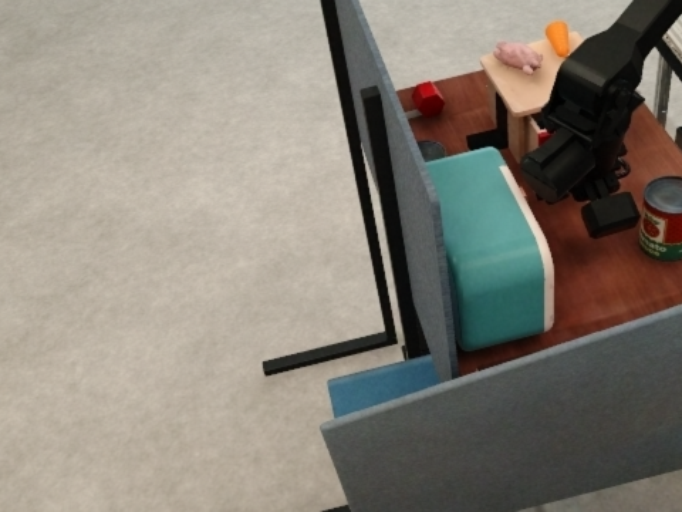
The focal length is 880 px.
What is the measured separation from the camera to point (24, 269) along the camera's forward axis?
2.321 meters

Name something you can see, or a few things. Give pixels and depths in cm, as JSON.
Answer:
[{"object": "pink toy", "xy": [516, 54], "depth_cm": 122.9}, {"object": "red hexagonal block", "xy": [422, 98], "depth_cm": 135.2}]

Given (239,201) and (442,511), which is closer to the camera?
(442,511)

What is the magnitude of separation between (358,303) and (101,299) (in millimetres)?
657

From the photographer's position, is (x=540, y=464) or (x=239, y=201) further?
(x=239, y=201)

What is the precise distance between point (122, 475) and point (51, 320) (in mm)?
530

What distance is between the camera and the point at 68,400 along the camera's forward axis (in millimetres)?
1982

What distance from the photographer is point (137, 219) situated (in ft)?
7.842

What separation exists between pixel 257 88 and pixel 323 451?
1.351 meters

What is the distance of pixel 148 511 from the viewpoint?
1748 millimetres

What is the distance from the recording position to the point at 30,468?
1.867m

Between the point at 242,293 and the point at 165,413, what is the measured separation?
361 millimetres

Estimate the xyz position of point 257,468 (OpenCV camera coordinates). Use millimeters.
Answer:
(-168, 430, 1775)

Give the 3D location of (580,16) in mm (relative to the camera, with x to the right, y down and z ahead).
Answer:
(750, -750, 2737)

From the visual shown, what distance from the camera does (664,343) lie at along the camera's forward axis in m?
0.898

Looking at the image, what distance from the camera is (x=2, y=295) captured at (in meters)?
2.265

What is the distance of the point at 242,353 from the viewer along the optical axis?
1.996m

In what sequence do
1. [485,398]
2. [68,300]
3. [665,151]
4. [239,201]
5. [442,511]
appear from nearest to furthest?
[485,398], [442,511], [665,151], [68,300], [239,201]
